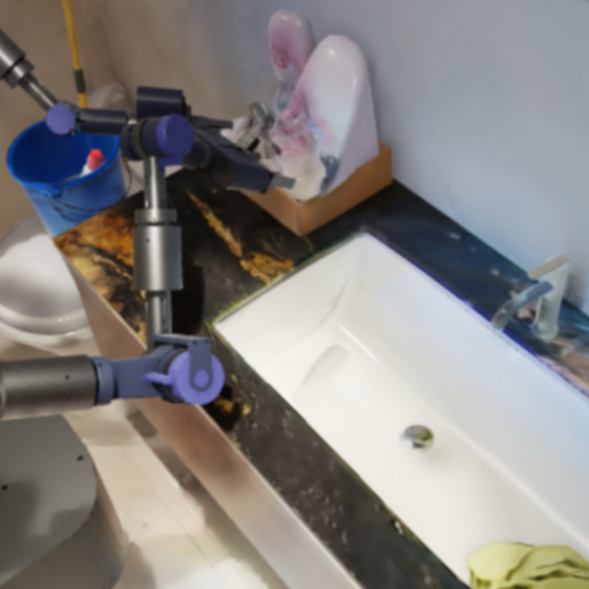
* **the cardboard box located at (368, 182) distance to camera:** 1.68m
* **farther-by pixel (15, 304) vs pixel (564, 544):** 0.75m
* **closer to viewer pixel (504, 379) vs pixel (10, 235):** Pixel (504, 379)
